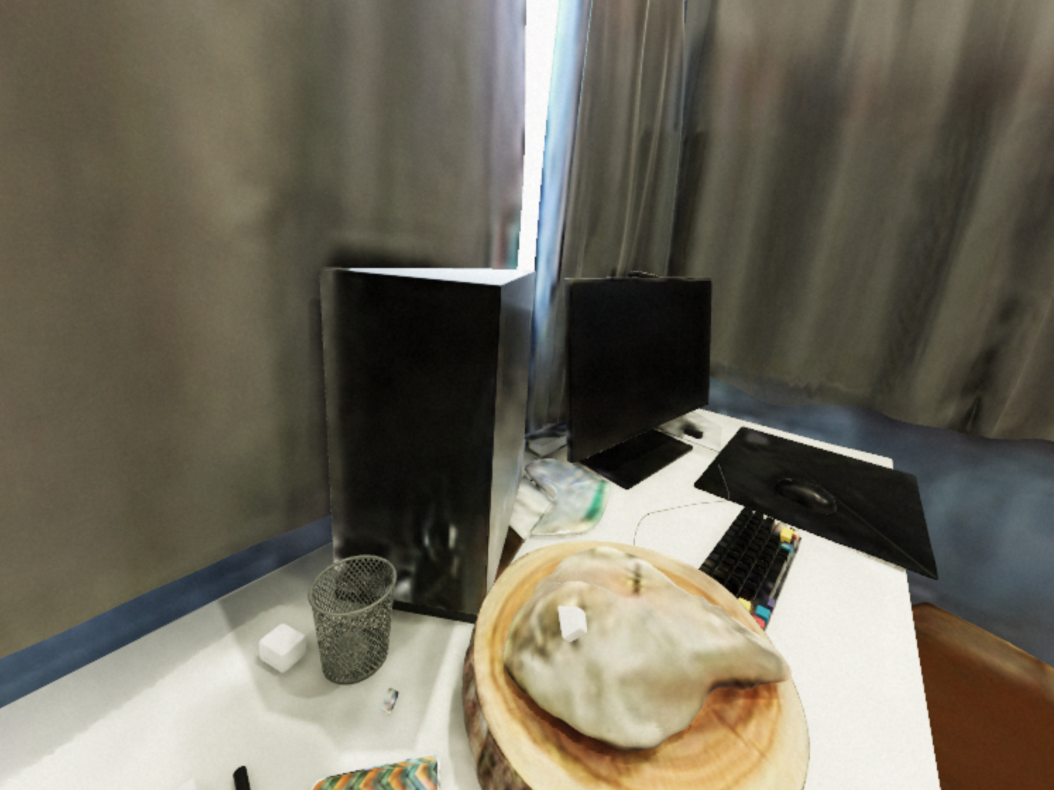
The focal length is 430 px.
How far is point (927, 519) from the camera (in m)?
1.22
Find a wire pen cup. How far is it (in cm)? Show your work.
Location: (360, 669)
Edges: (313, 615), (390, 623)
Span in the image = sqrt((390 - 313)^2 + (623 - 615)^2) = 77 px
Actual span ≈ 8.0 cm
Depth = focal length * actual span / span in the image = 430 * 8.0 / 77 = 44.7 cm
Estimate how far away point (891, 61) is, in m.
1.05
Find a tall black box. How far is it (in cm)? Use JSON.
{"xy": [456, 453], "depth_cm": 49.7}
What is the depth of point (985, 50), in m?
0.94
